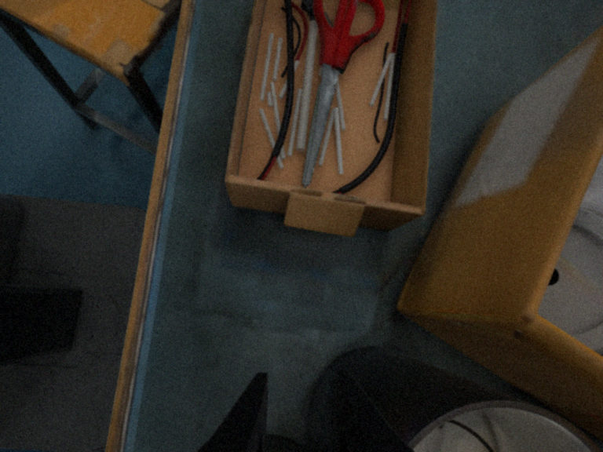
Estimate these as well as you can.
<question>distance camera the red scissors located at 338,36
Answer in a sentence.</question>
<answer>Seen from the camera, the red scissors located at 338,36 lies at a depth of 30.6 centimetres.</answer>
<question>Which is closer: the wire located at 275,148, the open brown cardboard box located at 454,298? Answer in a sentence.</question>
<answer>Looking at the wire located at 275,148 and the open brown cardboard box located at 454,298, the camera sits closer to the open brown cardboard box.</answer>
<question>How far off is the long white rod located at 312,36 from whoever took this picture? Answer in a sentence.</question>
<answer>The camera sees the long white rod located at 312,36 at a depth of 31.3 centimetres.</answer>
